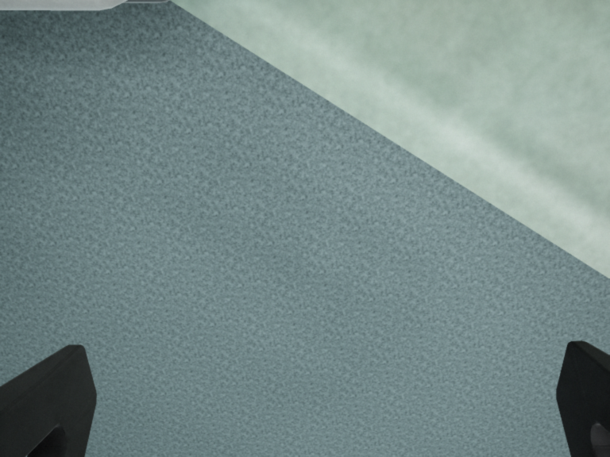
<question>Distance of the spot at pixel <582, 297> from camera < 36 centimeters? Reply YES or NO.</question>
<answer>NO</answer>
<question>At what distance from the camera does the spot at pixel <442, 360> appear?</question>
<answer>Estimated at 71.6 centimeters.</answer>
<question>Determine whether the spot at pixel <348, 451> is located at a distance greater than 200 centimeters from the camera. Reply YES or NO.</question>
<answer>NO</answer>
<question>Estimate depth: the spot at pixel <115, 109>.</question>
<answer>About 58.4 centimeters.</answer>
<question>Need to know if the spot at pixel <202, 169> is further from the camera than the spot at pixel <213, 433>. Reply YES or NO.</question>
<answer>NO</answer>
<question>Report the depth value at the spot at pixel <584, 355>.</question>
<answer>10.6 centimeters from the camera.</answer>
